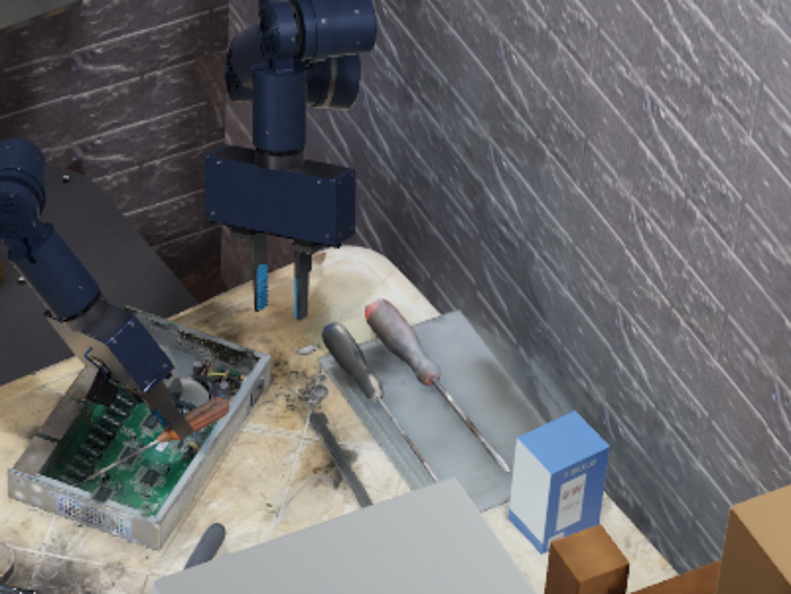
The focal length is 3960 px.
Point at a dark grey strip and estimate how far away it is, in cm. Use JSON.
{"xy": [348, 474], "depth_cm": 428.2}
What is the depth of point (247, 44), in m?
4.242
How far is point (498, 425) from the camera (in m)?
4.353
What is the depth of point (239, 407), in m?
4.307
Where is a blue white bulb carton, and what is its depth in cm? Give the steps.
Pixel: (563, 448)
Endpoints: (512, 477), (603, 487)
Apparent span = √((603 - 512)² + (487 - 477)²) = 92 px
Actual span ≈ 9.6 cm
Distance = focal length · actual span / apparent span = 3960 · 9.6 / 92 = 413.2 cm
